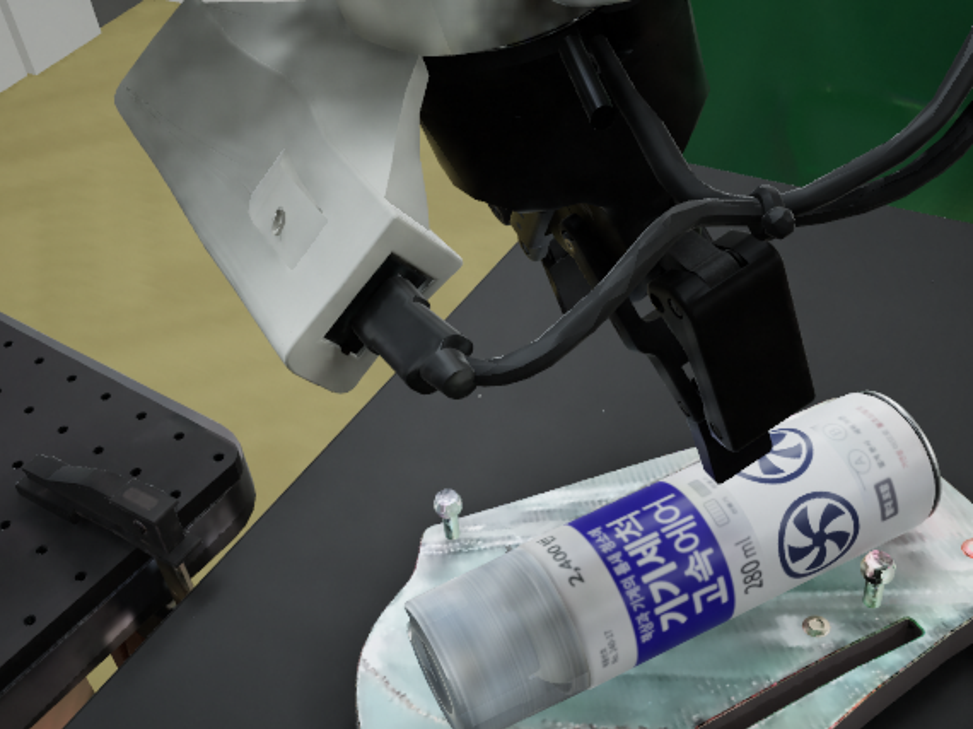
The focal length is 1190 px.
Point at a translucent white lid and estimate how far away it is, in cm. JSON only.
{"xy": [497, 617], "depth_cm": 42.6}
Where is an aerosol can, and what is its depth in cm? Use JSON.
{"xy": [623, 610], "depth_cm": 43.1}
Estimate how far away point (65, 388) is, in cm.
65.5
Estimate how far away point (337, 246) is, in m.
0.232
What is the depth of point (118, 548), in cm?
56.1
